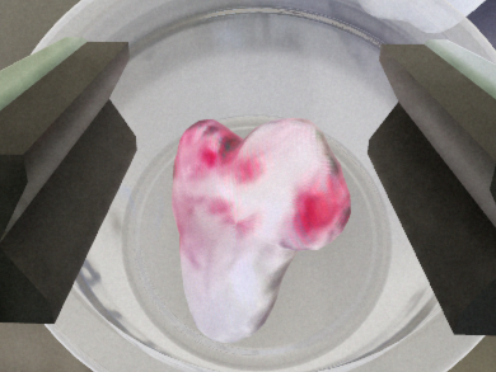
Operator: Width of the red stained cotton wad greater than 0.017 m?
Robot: Yes.
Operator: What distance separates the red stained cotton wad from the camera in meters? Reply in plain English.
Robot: The estimated depth of the red stained cotton wad from the camera is 0.130 m.
